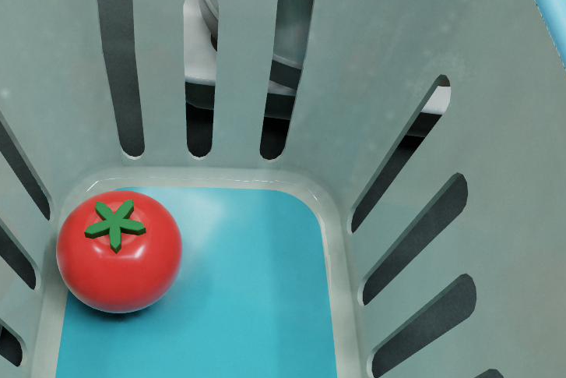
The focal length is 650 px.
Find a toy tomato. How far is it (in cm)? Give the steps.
Pixel: (100, 242)
Edges: (56, 251), (182, 251)
Span in pixels = 182 - 56 = 126 px
Real span ~ 4.5 cm
Distance from the camera = focal length * real span / span in pixels = 650 * 4.5 / 126 = 23.2 cm
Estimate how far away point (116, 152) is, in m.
0.274
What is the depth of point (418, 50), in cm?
21.2
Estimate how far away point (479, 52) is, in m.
0.182
